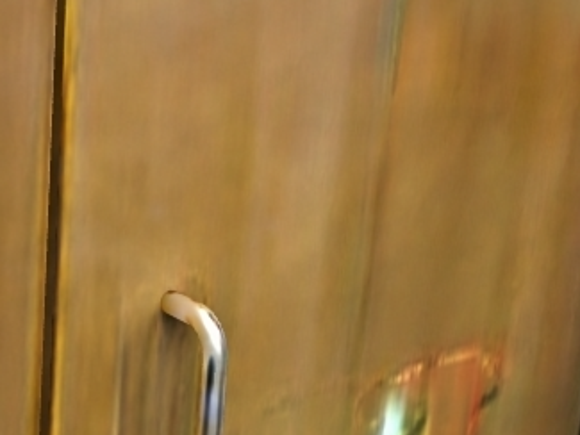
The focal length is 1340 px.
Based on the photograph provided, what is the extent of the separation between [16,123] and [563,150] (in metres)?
0.306

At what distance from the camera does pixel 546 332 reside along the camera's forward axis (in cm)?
69.4

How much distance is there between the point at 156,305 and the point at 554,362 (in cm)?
27.0

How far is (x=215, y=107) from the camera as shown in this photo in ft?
1.690

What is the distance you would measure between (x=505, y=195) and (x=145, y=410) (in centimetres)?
21.6

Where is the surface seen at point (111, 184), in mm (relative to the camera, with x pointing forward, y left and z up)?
(493, 65, 12)

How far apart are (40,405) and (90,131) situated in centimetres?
10.4

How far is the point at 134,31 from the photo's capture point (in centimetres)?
48.3

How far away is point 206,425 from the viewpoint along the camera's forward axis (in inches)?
20.00

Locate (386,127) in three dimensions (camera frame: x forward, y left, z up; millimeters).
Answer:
(578, -42, 39)

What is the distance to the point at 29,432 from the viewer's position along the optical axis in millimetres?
497

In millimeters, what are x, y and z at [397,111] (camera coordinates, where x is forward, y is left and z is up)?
(580, -46, 46)

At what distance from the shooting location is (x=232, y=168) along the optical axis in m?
0.528

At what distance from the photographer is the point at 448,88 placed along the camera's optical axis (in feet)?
1.962

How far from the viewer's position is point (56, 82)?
472 millimetres

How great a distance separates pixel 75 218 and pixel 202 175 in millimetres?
57

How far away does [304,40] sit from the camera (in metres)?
0.536
